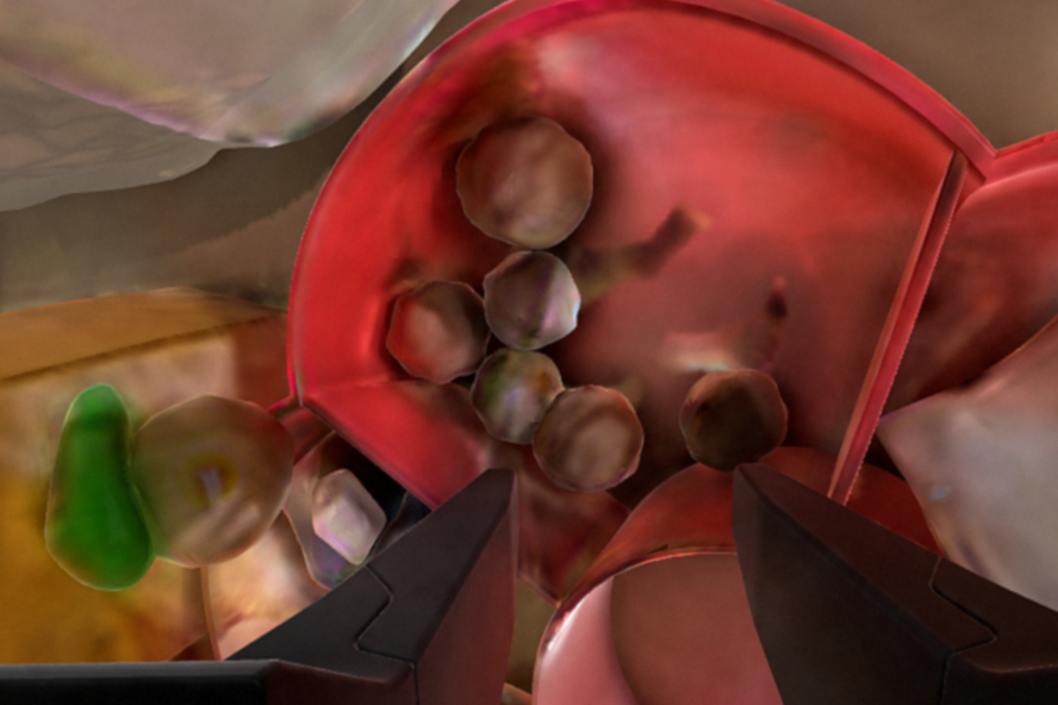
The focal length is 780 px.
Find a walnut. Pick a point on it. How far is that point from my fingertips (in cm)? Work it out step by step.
Where the fingertips would meet: at (624, 502), depth ≈ 11.1 cm
Walnut: at (526, 297), depth ≈ 17.2 cm
Ahead = object depth − fingertip depth = 17.2 − 11.1 = 6.1 cm
Right of the fingertips ≈ -1.7 cm
Down from the fingertips ≈ -3.1 cm
Distance = √(ahead² + right² + down²) = √(6.1² + (-1.7)² + (-3.1)²) = 7.1 cm
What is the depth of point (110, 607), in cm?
19.4
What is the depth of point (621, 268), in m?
0.183
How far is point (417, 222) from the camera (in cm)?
18.2
